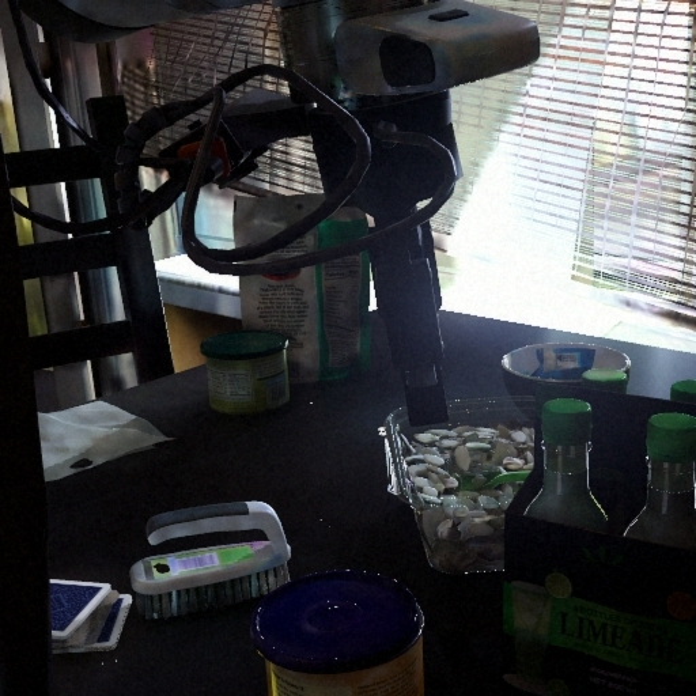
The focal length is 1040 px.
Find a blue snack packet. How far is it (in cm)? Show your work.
Pixel: (560, 359)
Edges: (540, 363), (592, 363)
Span in pixels = 592 - 540 = 52 px
Physical span: about 4.4 cm
Depth = focal length * physical span / span in pixels = 1040 * 4.4 / 52 = 88.0 cm
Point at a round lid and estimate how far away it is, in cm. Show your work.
Pixel: (373, 617)
Edges: (250, 622), (420, 622)
Span in pixels = 420 - 250 = 170 px
Physical span: about 8.9 cm
Depth = focal length * physical span / span in pixels = 1040 * 8.9 / 170 = 54.4 cm
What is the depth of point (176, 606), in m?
0.678
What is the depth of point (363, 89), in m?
0.490
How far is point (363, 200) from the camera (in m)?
0.523
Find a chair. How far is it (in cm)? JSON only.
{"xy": [48, 256], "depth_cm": 147.0}
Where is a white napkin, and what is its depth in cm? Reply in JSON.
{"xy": [98, 431], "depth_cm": 99.5}
